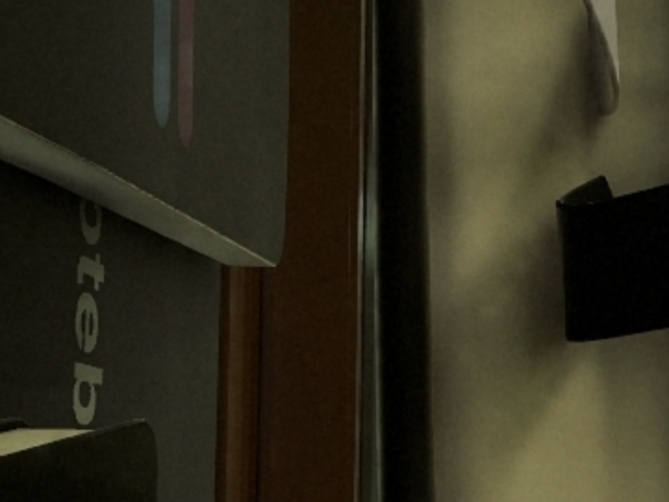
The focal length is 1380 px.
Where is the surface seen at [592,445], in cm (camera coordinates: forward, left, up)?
(5.4, -1.0, -0.8)

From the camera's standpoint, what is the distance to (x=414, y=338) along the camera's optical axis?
0.053m

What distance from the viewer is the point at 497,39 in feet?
0.195

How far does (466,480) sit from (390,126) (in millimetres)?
14

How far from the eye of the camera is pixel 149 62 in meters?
0.186

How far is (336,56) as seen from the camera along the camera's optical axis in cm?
35.6

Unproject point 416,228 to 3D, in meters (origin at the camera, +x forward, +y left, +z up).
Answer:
(0.055, -0.003, 0.001)

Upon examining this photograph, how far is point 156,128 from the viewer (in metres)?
0.190

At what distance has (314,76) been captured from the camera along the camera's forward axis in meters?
0.357

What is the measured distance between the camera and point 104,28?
0.547 feet

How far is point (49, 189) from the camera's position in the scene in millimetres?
188

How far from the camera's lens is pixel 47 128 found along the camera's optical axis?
14.8 cm

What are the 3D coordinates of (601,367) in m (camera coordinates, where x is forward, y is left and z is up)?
(0.055, -0.011, -0.005)
